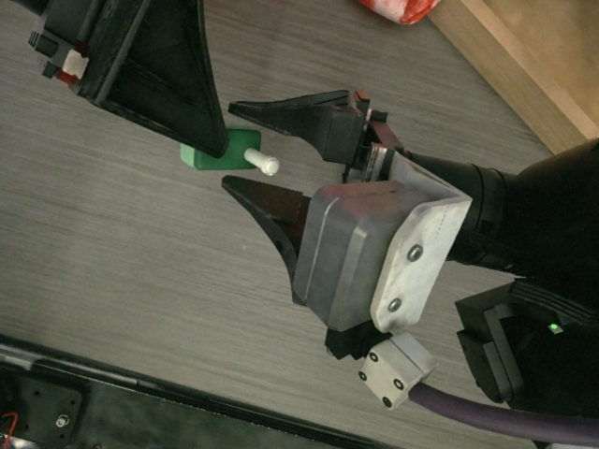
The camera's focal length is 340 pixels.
What's the distance from my viewpoint to point (377, 23)?
A) 0.185 m B) 0.395 m
B
What is the depth value of point (510, 387)?
A) 0.295 m B) 0.173 m
B
nearer the camera? point (166, 122) or point (49, 122)
A) point (166, 122) B) point (49, 122)
A
Find the depth of point (314, 152).
A) 1.904 m B) 0.867 m C) 0.395 m
C
Seen from the camera, which is farther off, point (239, 67) or point (197, 123)?
A) point (239, 67) B) point (197, 123)
A
How far do you reckon point (49, 122) is from point (197, 123)?
A) 0.302 m B) 0.148 m
A
How far is point (239, 67) from point (377, 23)?
A) 0.171 m B) 0.091 m
A
